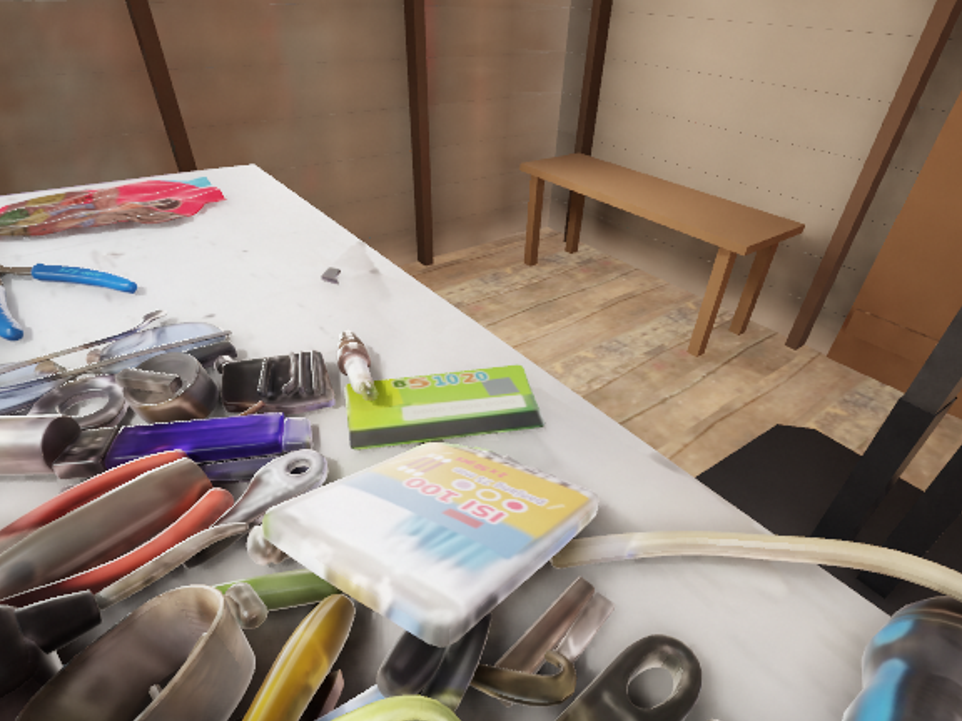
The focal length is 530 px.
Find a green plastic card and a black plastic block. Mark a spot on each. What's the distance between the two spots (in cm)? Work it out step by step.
Green plastic card: pixel (403, 414), depth ≈ 25.3 cm
Black plastic block: pixel (288, 381), depth ≈ 26.0 cm
Offset in the image plane ≈ 5.9 cm
Depth offset = 26.0 − 25.3 = 0.7 cm
Straight-line distance = √(offset in the image plane² + depth offset²) = √(5.9² + 0.7²) = 5.9 cm
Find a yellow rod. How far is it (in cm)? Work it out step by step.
Position in the image: (301, 681)
Edge pixels: (259, 689), (301, 715)
Size in the image = √((301 − 259)² + (715 − 689)²) = 49 px
True size ≈ 1.2 cm
Distance from the camera = focal length × true size / size in the image = 530 × 1.2 / 49 = 13.0 cm
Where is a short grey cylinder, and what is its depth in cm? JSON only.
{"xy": [151, 396], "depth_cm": 23.6}
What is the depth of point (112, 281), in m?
0.336
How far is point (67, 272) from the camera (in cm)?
34.2
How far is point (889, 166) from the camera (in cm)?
166.7
